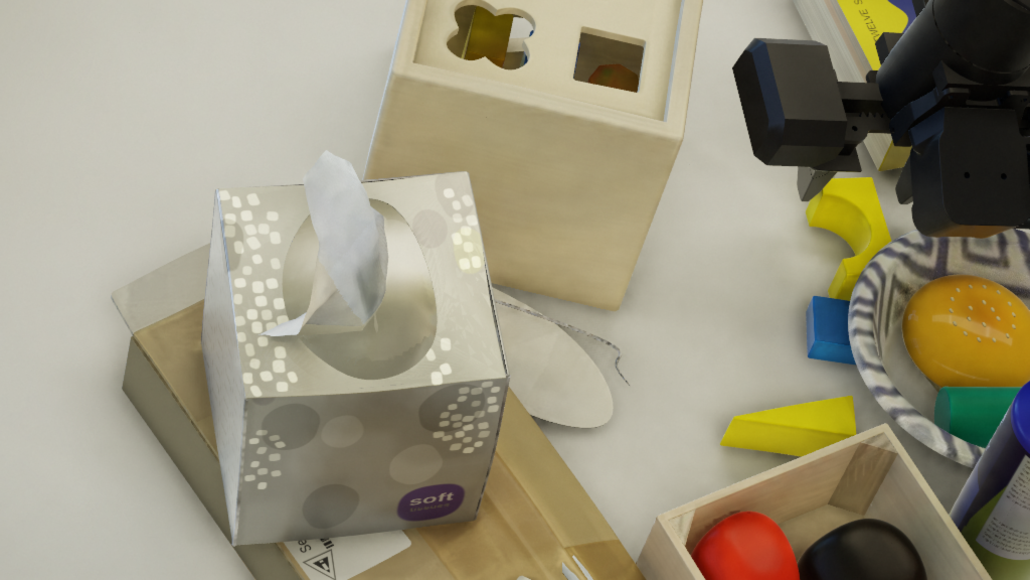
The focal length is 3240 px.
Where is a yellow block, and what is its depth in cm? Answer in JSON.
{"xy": [757, 433], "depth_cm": 156.8}
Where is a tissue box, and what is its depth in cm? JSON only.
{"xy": [409, 405], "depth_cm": 136.3}
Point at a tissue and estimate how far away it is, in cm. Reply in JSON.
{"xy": [341, 281], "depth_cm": 134.8}
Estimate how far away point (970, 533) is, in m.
1.515
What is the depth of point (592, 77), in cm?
161.4
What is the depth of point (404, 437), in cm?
138.7
